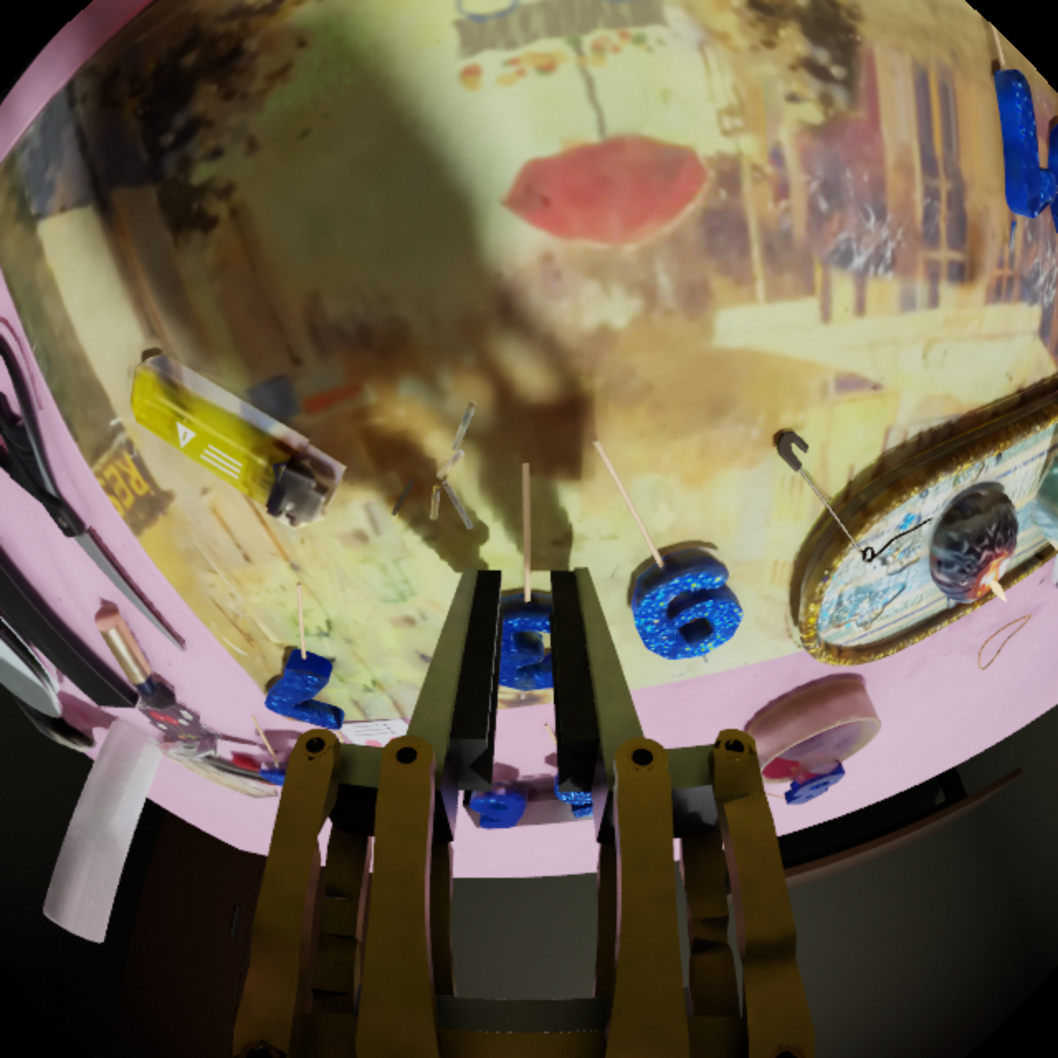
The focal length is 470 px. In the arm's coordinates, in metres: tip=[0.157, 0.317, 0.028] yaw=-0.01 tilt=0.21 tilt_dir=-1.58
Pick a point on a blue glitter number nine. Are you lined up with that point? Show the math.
Blue glitter number nine: pixel (667, 632)
Spot straight below the gripper: (526, 570)
Error right in the picture ≈ 0.054 m
Error up in the picture ≈ -0.027 m
Picture right, in the arm's axes = (cos(yaw), sin(yaw)) = (cos(-0.01), sin(-0.01)) = (1.000, -0.010)
Picture up, in the arm's axes = (-sin(yaw), cos(yaw)) = (0.010, 1.000)
Move = error right * picture right + error up * picture up = 0.054 * (1.000, -0.010) + (-0.027) * (0.010, 1.000) = (0.054, -0.028) m
Target = tip + move = (0.157, 0.317) + (0.054, -0.028) = (0.211, 0.289) m
Length of the move = sqrt(0.054^2 + (-0.028)^2) = 0.061 m
Lined up (within 0.02 m)? 0.061 >= 0.02, so no
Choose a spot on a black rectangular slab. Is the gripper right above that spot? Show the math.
Black rectangular slab: pixel (45, 625)
Spot straight below the gripper: (526, 570)
Error right in the picture ≈ -0.325 m
Error up in the picture ≈ -0.060 m
Picture right, in the arm's axes = (cos(yaw), sin(yaw)) = (cos(-0.01), sin(-0.01)) = (1.000, -0.010)
Picture up, in the arm's axes = (-sin(yaw), cos(yaw)) = (0.010, 1.000)
Move = error right * picture right + error up * picture up = -0.325 * (1.000, -0.010) + (-0.060) * (0.010, 1.000) = (-0.326, -0.057) m
Target = tip + move = (0.157, 0.317) + (-0.326, -0.057) = (-0.169, 0.260) m
Length of the move = sqrt((-0.326)^2 + (-0.057)^2) = 0.331 m
Lined up (within 0.02 m)? 0.331 >= 0.02, so no
